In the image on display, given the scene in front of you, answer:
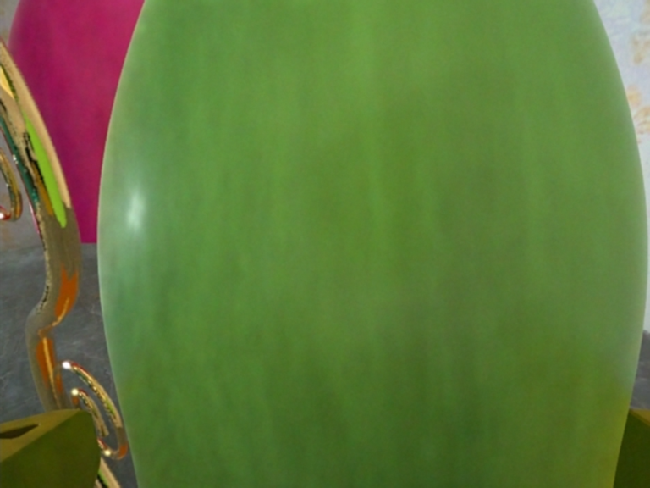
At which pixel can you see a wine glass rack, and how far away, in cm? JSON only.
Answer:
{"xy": [55, 223], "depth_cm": 11.6}

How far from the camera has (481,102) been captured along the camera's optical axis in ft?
0.14

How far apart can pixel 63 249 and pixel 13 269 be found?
0.55 m

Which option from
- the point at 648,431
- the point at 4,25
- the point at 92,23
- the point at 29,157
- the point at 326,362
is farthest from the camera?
the point at 4,25

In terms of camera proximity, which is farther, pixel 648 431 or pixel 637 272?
pixel 648 431

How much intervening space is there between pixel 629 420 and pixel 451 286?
0.06 m

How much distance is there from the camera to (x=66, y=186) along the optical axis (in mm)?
115

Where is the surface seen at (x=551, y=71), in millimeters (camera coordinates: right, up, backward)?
(20, 15, -46)

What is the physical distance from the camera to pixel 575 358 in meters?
0.05

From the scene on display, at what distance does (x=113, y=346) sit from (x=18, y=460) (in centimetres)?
3.0

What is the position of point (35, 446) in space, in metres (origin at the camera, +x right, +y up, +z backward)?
(-0.044, -0.031, -0.078)

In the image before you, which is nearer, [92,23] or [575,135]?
[575,135]

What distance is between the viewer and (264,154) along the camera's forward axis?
0.04m

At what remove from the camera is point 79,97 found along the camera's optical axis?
0.597 ft

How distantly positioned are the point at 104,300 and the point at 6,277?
0.60 meters

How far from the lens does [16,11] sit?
0.621 ft

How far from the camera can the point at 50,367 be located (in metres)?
0.17

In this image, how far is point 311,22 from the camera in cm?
4.3
